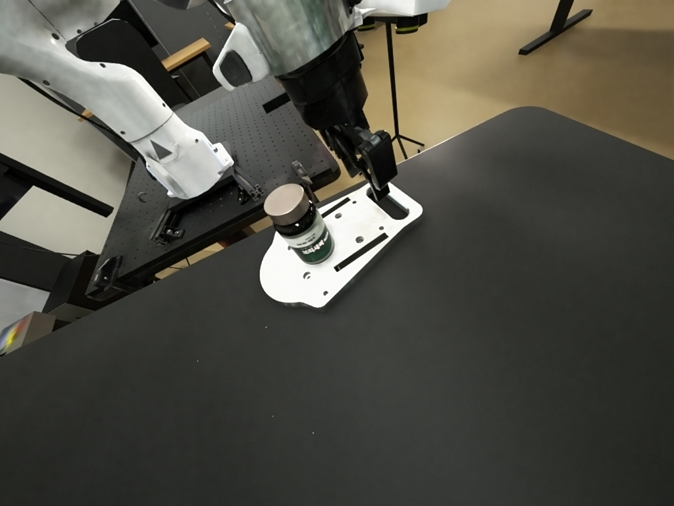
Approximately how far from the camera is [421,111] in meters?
1.79

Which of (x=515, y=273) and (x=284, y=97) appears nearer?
(x=515, y=273)

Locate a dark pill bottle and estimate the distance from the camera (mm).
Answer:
(312, 246), 311 mm

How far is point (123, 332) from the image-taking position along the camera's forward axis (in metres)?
0.43

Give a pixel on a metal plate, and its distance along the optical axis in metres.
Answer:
(356, 239), 0.358 metres

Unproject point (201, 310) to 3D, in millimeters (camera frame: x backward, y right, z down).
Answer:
(-399, -244, 104)

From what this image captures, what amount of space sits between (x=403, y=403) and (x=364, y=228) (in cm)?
23.7

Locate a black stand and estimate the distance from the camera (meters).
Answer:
(389, 47), 0.962 meters

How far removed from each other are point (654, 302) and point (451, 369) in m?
0.21

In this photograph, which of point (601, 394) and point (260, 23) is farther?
point (601, 394)

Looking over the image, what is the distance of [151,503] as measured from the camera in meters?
0.26

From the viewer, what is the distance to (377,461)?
0.736ft

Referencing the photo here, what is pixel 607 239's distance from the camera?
267 mm

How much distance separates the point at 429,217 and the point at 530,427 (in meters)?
0.27

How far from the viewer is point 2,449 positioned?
0.37 m

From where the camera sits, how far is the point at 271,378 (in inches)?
11.77

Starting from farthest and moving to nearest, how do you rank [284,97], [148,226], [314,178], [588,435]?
1. [284,97]
2. [148,226]
3. [314,178]
4. [588,435]

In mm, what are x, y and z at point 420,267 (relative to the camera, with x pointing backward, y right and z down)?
(-319, 120, 21)

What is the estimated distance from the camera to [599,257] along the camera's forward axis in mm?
260

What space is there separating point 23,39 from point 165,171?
0.22 meters
